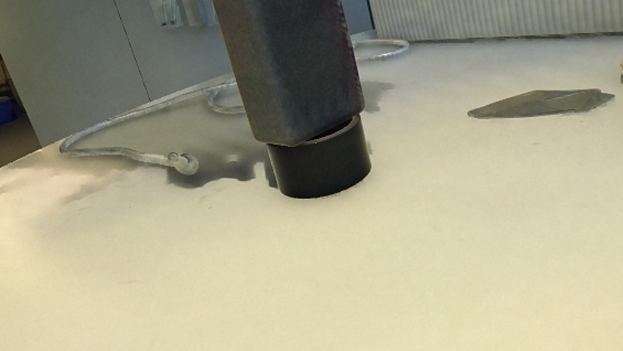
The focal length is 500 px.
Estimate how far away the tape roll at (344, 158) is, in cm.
22.9
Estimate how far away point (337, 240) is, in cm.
18.5
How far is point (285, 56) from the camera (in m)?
0.204
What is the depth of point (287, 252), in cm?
18.5
